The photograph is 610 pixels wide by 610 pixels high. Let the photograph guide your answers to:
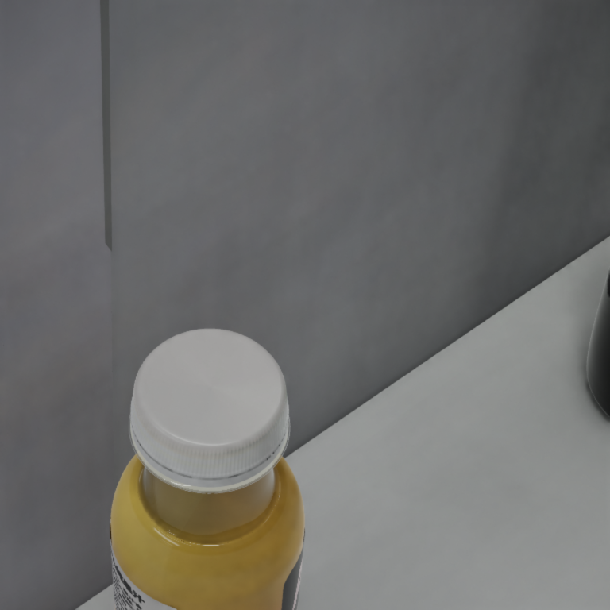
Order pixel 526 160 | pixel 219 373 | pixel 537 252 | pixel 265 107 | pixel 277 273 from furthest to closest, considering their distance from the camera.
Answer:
pixel 537 252
pixel 526 160
pixel 277 273
pixel 265 107
pixel 219 373

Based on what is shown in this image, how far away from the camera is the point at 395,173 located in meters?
0.606

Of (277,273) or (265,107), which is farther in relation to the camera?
(277,273)

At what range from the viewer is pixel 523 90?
628 mm

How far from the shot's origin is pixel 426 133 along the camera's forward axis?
602mm

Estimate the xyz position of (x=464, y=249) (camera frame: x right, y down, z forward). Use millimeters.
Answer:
(56, -20, 678)

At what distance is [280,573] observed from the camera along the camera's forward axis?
511 millimetres

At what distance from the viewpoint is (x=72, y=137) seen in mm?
472

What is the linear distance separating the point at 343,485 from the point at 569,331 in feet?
0.370

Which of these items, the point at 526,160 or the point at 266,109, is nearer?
the point at 266,109

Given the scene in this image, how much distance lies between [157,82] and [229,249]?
0.090 metres

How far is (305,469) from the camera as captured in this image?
0.687 meters

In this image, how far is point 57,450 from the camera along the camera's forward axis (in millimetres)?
569

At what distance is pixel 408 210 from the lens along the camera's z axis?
2.063 ft

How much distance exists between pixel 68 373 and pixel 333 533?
0.525 feet

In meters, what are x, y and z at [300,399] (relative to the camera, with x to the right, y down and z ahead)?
(-0.002, 0.033, 0.668)

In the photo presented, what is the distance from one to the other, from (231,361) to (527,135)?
0.211 meters

